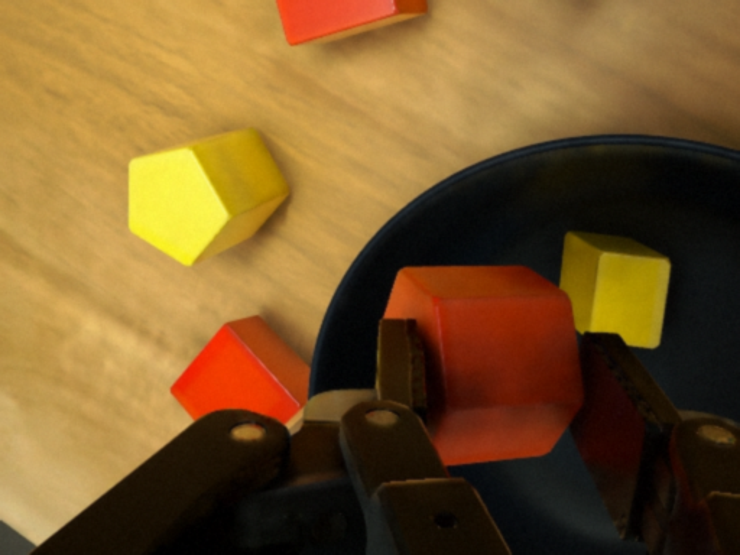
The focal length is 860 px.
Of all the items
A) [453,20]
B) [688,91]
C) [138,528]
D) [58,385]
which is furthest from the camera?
[58,385]

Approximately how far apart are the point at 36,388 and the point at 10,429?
0.032m

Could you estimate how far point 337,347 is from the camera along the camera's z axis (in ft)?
0.808

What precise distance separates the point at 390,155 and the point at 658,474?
0.577 feet

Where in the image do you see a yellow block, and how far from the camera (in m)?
[184, 223], 0.276 m

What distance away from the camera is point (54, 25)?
1.061ft

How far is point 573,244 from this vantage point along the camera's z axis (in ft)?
0.846

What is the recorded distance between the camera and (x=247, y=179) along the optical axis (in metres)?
0.285

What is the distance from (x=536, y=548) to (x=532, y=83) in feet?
0.501

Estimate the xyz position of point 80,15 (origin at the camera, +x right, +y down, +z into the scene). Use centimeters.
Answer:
(-10.7, -9.7, 31.7)

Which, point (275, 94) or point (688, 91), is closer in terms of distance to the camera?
point (688, 91)

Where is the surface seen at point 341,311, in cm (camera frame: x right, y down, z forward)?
(-0.8, 0.9, 23.7)

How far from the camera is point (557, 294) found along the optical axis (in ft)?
0.532

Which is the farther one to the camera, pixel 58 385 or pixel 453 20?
pixel 58 385

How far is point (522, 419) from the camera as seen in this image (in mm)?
158

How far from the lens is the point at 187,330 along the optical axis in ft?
1.120

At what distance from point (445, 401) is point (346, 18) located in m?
0.140

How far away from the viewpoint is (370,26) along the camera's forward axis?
0.262 meters
